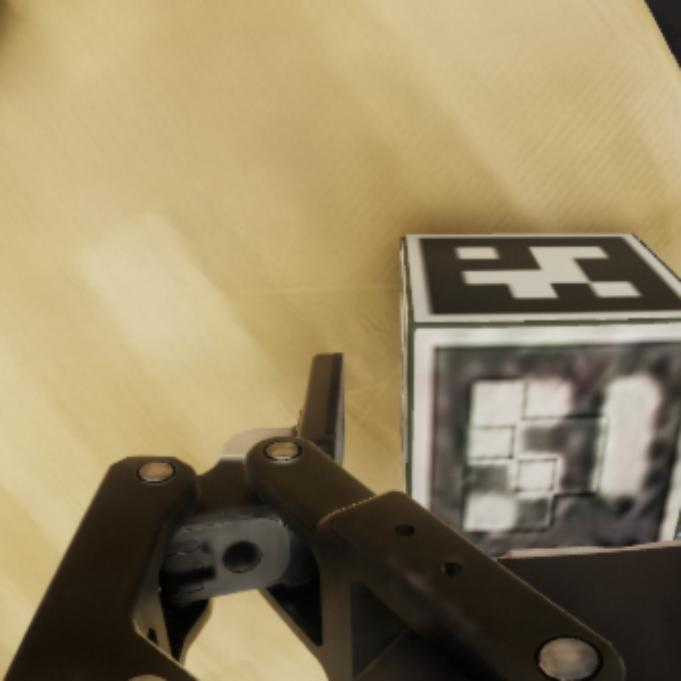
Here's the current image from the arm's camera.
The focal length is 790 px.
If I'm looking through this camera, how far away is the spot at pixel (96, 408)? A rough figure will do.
about 8 in

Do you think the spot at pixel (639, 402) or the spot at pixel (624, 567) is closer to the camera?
the spot at pixel (624, 567)

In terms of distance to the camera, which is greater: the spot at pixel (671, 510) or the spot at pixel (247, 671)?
the spot at pixel (247, 671)

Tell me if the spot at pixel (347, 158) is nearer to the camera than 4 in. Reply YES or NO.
NO

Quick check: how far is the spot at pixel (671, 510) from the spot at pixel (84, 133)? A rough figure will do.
about 6 in

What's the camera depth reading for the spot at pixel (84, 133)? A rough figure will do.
about 7 in

